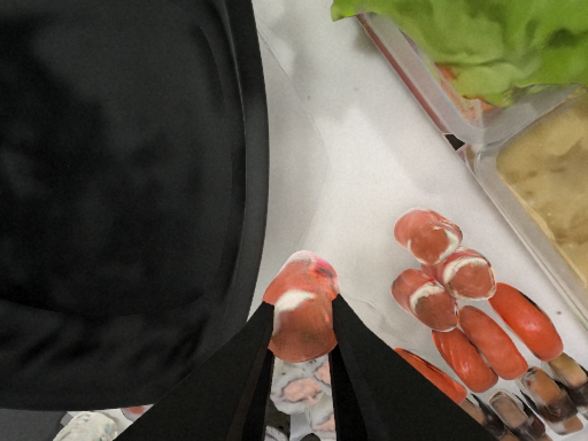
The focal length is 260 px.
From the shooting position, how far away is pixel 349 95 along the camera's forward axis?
176 millimetres

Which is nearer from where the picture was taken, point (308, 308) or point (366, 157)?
point (308, 308)

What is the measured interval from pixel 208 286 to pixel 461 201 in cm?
20.4

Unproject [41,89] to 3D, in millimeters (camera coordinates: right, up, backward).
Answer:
(-178, 93, -180)

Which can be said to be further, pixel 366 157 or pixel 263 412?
pixel 366 157

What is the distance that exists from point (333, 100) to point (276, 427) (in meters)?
0.247

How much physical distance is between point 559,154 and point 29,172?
0.374 meters

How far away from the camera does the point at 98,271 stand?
0.206 metres

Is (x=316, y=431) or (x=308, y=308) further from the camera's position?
(x=316, y=431)

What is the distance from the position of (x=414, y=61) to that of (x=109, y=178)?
21.6cm

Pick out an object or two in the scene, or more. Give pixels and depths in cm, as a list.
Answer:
- salmon sushi (306,340): 9.4 cm
- salmon nigiri (456,348): 18.8 cm

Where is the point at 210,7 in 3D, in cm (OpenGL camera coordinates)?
(-5.3, 13.5, -16.2)

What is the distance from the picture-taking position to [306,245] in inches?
7.82

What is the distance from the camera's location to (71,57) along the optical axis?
0.175 m

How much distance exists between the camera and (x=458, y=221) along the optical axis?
0.191 metres

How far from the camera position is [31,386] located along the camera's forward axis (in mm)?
170

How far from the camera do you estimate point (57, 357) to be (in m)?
0.190

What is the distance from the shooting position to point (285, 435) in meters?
0.196
